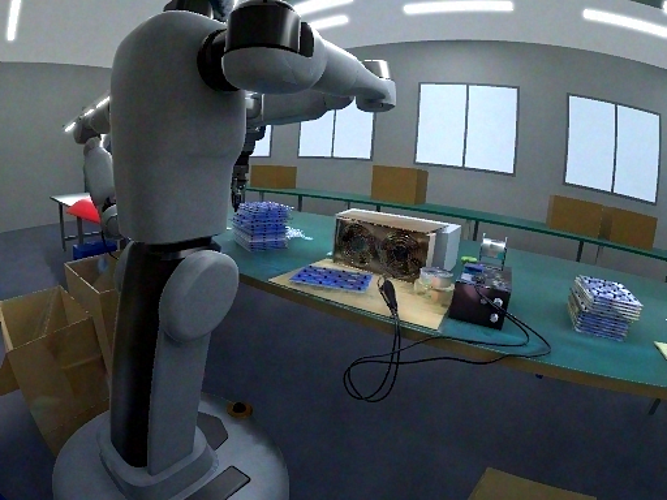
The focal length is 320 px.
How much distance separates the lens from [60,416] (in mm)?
622

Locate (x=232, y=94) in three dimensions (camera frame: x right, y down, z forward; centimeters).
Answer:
(-15.8, -24.3, 43.5)

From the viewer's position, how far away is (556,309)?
595mm

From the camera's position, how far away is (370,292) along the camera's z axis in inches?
25.56

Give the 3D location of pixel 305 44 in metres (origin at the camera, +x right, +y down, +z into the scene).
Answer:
(-0.039, -0.284, 0.373)

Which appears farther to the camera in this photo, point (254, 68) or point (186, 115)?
point (186, 115)

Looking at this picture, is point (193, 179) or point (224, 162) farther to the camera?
point (224, 162)

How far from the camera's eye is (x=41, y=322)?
847mm

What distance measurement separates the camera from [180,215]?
0.45m

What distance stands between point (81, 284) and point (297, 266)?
0.78 m

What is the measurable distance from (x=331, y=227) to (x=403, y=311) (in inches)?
34.76

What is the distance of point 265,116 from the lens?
2.387 feet

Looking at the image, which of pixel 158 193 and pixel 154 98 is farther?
pixel 158 193

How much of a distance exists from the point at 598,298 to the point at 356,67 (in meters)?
0.63

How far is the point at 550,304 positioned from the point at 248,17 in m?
0.81

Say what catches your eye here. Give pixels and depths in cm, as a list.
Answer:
- round tin (429, 275): 62.9 cm
- soldering station (469, 302): 52.4 cm
- open cardboard box (59, 374): 64.1 cm
- tan board (370, 298): 61.5 cm
- fume extractor (403, 258): 71.9 cm

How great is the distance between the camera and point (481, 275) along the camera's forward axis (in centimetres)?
53.5

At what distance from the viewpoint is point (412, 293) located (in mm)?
655
